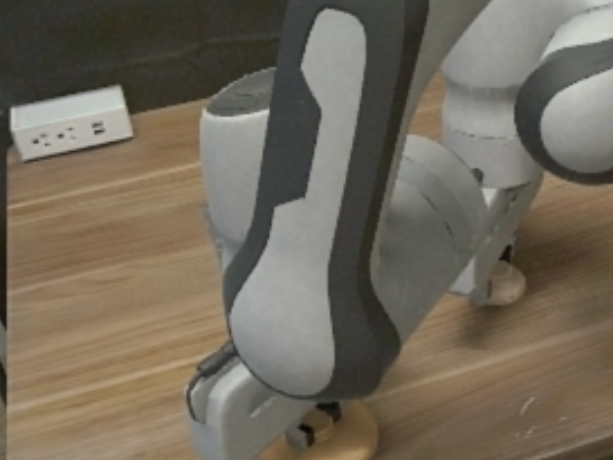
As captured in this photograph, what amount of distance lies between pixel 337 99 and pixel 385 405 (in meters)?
0.415

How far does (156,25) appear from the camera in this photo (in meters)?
1.195

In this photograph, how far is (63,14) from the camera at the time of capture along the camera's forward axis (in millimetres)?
1138

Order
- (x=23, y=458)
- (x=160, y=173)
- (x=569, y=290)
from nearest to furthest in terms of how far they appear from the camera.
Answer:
(x=23, y=458) < (x=569, y=290) < (x=160, y=173)

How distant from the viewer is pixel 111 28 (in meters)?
1.178

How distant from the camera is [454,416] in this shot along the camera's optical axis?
734 mm

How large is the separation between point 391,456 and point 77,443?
0.850 feet

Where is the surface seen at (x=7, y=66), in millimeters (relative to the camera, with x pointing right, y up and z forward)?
(-367, 202, 1182)

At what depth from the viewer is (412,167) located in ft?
1.703

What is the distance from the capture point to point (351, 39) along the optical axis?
0.380m

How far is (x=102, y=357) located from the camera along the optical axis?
0.852 metres

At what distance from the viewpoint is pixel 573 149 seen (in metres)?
0.607

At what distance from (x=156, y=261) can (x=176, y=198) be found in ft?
0.389

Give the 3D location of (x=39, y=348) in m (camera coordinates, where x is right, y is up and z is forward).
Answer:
(-0.246, -0.110, 0.874)

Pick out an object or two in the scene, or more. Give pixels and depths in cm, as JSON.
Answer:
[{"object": "white power strip", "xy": [111, 120], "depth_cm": 117.1}]

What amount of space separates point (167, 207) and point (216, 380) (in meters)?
0.471

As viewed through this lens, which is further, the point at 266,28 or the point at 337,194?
the point at 266,28

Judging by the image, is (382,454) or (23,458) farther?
(23,458)
